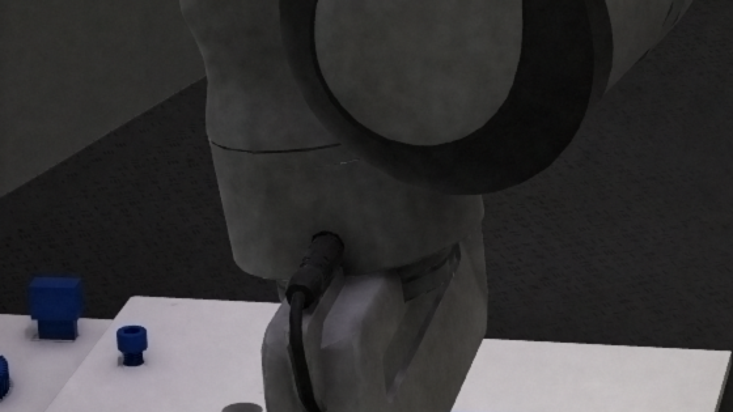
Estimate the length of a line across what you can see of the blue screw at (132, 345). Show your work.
Physical size ≈ 1.7 cm
Edge pixels: (132, 326), (132, 365)
Size in the image = 365 − 326 = 39 px
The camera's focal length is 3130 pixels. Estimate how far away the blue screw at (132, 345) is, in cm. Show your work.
Distance = focal length × physical size / size in the image = 3130 × 1.7 / 39 = 136.4 cm
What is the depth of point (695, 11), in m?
1.871
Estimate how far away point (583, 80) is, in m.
0.913
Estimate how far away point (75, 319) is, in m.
1.393
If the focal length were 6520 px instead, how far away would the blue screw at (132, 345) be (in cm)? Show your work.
Distance = focal length × physical size / size in the image = 6520 × 1.7 / 39 = 284.2 cm
